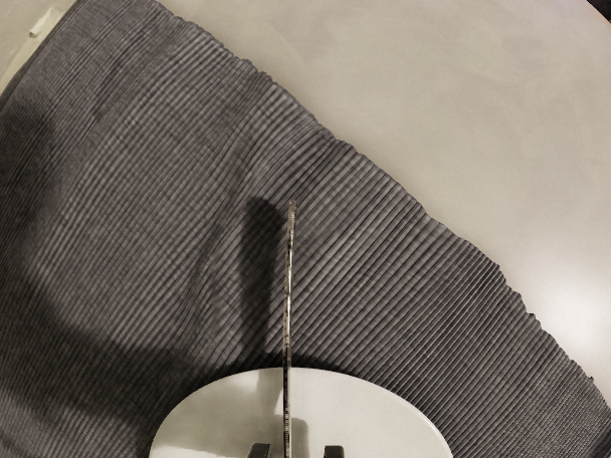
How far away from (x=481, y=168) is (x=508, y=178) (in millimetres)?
14

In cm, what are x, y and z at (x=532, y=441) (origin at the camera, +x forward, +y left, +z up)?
(12.1, -10.9, -10.2)

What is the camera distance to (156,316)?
0.14 metres

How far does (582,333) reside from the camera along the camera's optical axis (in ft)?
0.42

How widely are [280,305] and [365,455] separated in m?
0.07

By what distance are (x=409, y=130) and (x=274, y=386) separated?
0.383 feet

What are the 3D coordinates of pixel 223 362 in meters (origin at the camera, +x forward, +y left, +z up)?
(0.128, 0.033, -0.052)

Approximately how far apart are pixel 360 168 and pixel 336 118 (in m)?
0.03

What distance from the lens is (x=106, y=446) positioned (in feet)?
0.44

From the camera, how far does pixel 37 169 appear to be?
14.4 cm

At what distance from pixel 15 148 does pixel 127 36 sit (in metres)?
0.09

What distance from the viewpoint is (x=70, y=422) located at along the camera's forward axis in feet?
0.43

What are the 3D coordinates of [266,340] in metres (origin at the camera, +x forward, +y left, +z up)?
(0.131, 0.015, -0.043)

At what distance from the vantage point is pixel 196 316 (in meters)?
0.13

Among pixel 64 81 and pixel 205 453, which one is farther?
pixel 64 81

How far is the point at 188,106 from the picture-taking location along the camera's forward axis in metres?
0.14

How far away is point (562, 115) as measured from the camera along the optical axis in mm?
137

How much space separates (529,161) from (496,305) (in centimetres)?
6.9

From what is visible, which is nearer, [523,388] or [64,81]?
[523,388]

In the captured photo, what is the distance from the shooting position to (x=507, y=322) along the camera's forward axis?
0.420 feet
